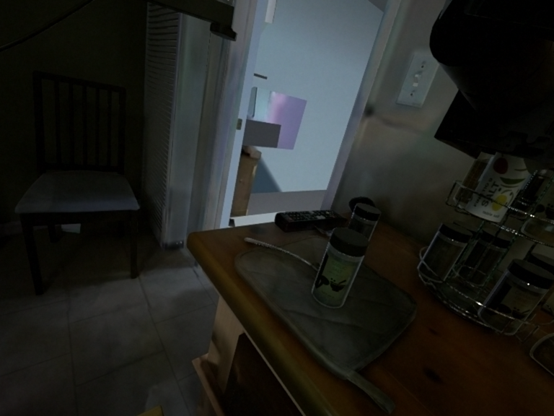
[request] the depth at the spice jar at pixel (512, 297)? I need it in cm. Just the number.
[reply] 32.6
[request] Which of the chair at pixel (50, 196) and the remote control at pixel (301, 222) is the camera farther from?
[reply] chair
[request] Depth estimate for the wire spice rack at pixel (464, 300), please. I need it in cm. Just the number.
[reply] 41.2
